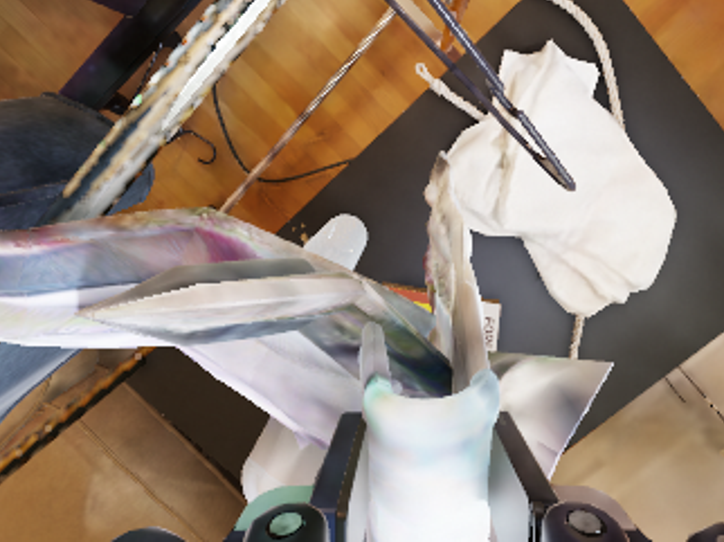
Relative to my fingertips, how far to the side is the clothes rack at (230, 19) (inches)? 2.8 in to the left to line up with the clothes rack at (230, 19).
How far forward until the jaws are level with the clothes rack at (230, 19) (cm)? 4.6 cm in the pointing direction.
